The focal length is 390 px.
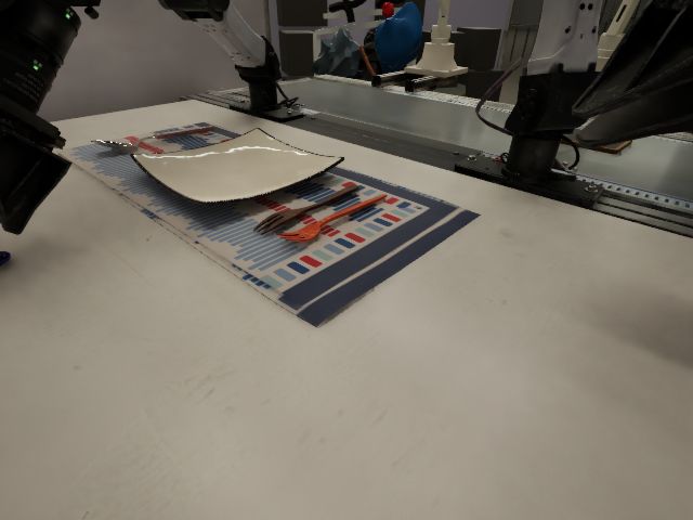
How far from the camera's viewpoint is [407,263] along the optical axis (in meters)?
0.387

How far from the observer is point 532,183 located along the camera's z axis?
54.9 cm

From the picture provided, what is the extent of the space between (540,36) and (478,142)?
261 mm

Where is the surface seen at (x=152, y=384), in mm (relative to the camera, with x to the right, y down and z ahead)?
(-130, 83, 263)

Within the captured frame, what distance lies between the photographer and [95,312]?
32.2 cm

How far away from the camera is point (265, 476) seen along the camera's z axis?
21.3cm

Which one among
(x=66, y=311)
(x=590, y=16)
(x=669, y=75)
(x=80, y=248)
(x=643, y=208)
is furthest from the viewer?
(x=643, y=208)

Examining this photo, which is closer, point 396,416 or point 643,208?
point 396,416

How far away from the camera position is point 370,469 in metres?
0.217

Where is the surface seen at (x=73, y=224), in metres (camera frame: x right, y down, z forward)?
(-0.310, -0.040, 0.446)

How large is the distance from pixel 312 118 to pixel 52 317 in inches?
26.39

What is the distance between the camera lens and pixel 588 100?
10.75 inches

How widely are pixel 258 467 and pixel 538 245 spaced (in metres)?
0.352

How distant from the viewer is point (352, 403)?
0.827 ft

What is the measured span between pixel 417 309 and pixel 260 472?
0.175 m

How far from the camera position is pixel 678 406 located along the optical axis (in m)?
0.253

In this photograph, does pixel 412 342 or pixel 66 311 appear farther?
pixel 66 311
